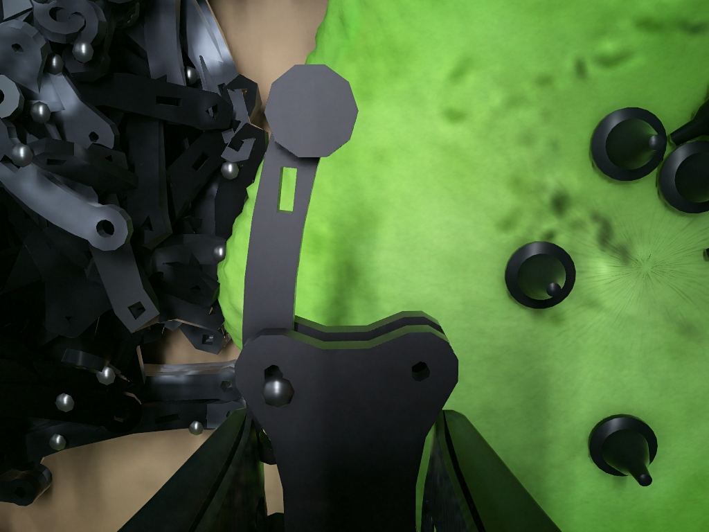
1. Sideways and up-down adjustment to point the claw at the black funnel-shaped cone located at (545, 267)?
Right 0.043 m / up 0.002 m
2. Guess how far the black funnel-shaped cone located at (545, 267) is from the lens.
0.127 m
